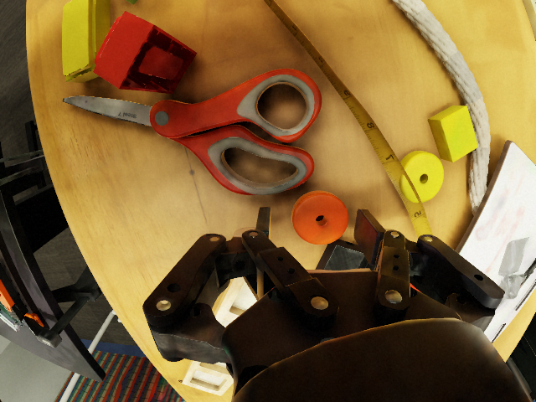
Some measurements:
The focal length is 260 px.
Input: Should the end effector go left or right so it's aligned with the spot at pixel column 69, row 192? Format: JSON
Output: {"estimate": "left"}
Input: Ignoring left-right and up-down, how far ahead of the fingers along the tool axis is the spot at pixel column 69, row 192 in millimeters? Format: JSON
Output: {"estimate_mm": 8}
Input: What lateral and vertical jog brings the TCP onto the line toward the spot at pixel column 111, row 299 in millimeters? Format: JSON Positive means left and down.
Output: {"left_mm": 193, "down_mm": 101}
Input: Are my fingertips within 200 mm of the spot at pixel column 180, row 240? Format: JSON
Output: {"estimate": true}
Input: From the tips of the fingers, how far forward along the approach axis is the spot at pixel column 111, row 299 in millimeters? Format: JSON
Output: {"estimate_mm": 7}
